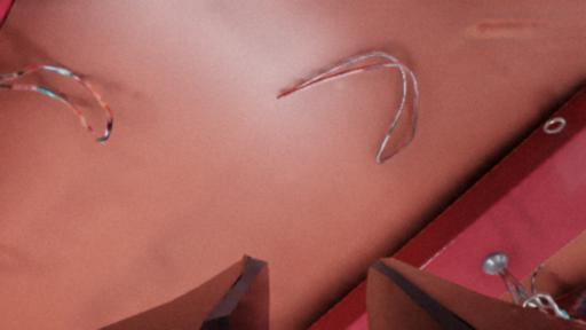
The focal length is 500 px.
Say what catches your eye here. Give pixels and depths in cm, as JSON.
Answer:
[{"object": "hook", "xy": [305, 85], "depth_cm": 16.3}]

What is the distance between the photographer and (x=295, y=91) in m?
0.164

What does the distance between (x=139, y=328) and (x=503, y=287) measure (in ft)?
0.600

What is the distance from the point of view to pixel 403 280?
0.230 feet

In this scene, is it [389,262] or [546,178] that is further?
[546,178]

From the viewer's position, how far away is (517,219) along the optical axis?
18.2cm

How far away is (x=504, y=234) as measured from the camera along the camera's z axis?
18.4 cm

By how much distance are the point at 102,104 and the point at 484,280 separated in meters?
0.152

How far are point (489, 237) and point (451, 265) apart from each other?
17 millimetres

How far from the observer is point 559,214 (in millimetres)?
184

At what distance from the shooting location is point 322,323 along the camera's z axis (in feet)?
0.692

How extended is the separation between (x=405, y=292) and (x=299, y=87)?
0.356 ft

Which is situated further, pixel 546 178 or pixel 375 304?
pixel 546 178

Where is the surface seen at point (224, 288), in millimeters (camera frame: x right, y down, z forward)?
(-9, 17, 68)

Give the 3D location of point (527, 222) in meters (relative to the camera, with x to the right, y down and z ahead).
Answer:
(0.085, 0.021, 0.183)

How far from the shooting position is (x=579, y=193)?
18.0cm

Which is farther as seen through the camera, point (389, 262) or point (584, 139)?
point (584, 139)

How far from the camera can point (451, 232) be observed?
185mm
